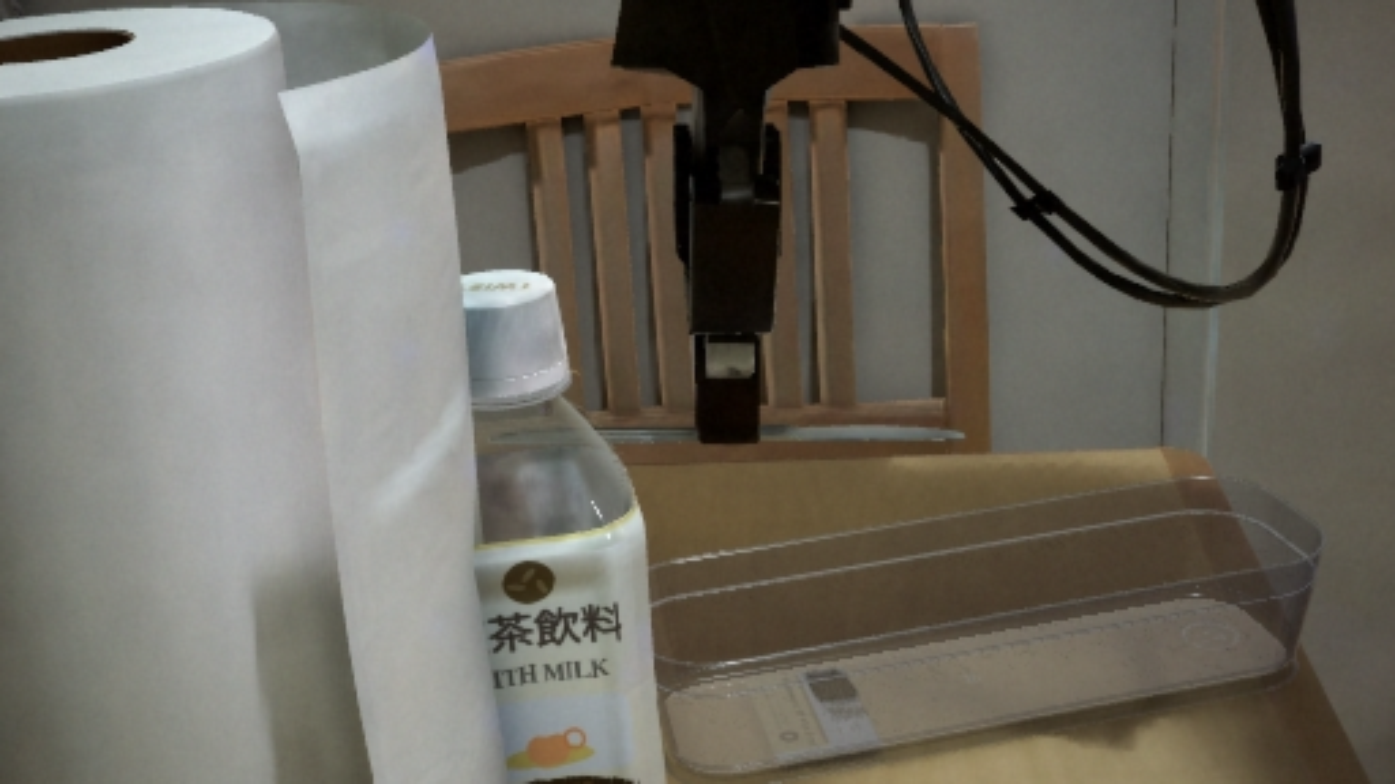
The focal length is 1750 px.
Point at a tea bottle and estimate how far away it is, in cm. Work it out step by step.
Pixel: (589, 660)
Endpoints: (476, 587), (647, 573)
Span in the image = √((647 − 476)² + (587 − 573)²) = 172 px
Actual span ≈ 4.1 cm
Distance from the camera = focal length × actual span ÷ span in the image = 1750 × 4.1 ÷ 172 = 41.7 cm
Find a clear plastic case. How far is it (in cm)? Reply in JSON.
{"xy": [1104, 638], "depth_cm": 60.2}
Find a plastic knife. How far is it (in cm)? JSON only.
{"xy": [933, 434], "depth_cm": 60.7}
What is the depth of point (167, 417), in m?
0.364
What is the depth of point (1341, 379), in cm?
164.0
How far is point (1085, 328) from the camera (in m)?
1.497
